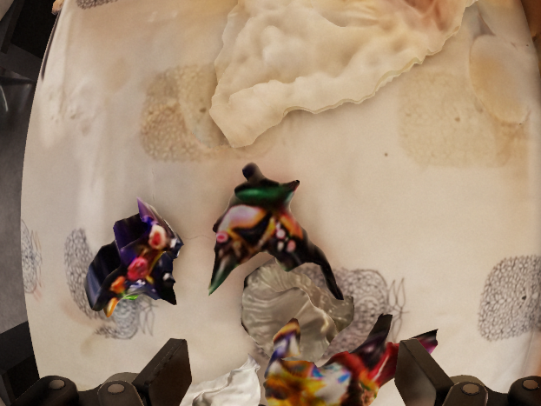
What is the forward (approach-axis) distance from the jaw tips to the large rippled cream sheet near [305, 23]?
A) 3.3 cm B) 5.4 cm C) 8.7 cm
C
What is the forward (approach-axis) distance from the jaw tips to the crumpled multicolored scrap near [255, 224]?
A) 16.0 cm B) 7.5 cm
B
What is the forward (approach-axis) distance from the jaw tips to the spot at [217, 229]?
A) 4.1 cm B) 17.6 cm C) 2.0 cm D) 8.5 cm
D
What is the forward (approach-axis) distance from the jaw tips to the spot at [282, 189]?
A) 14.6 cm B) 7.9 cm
B
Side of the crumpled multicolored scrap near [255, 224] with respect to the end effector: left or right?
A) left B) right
A
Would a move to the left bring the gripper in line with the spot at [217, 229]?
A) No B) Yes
B
